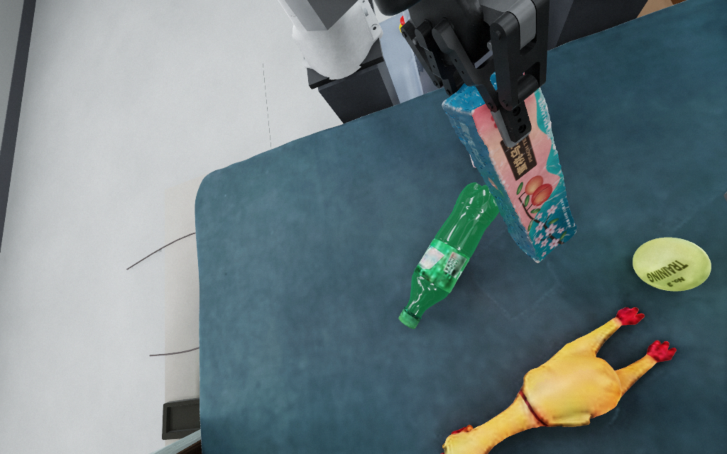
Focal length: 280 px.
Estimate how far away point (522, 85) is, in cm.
17.3
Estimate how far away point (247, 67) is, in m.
1.78
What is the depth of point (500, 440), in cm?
37.8
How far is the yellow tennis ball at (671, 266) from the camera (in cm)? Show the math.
Physical span: about 6.4 cm
Edge pixels: (671, 237), (671, 290)
Apparent span = 290 - 237 = 53 px
Distance = focal length * physical span / apparent span = 280 * 6.4 / 53 = 33.8 cm
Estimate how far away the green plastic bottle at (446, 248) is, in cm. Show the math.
Physical span: about 6.1 cm
Edge pixels: (432, 240), (468, 262)
Apparent span = sqrt((468 - 432)^2 + (262 - 240)^2) = 42 px
Distance = focal length * physical span / apparent span = 280 * 6.1 / 42 = 40.7 cm
